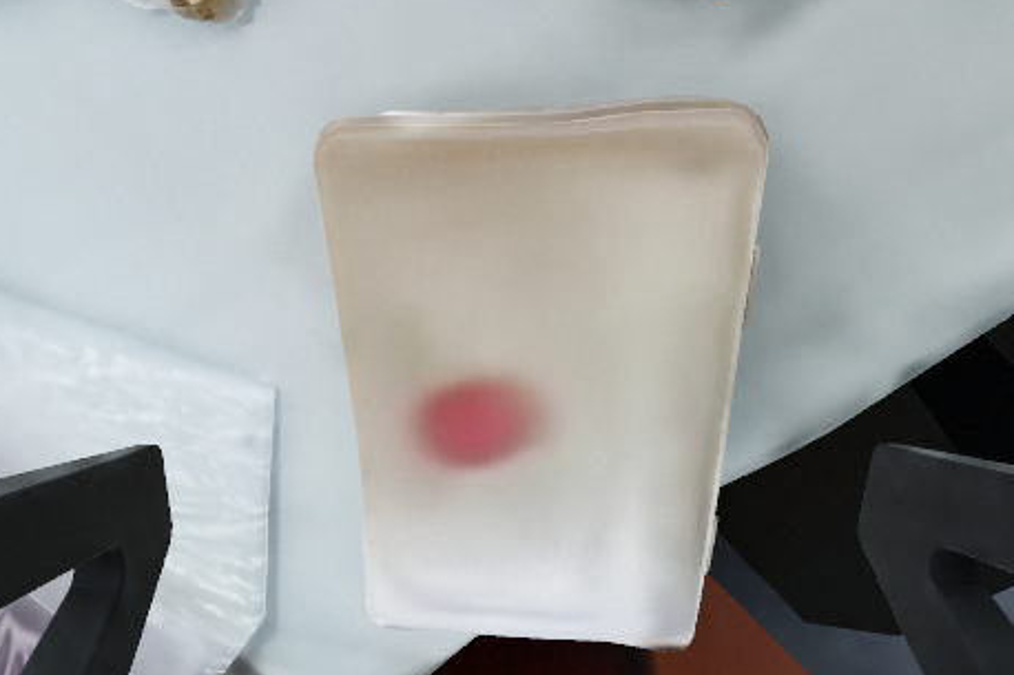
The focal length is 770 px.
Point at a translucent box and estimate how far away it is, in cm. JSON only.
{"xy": [497, 275], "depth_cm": 12.6}
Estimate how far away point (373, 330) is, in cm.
13.5
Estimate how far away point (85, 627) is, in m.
0.08
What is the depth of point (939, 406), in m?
0.46
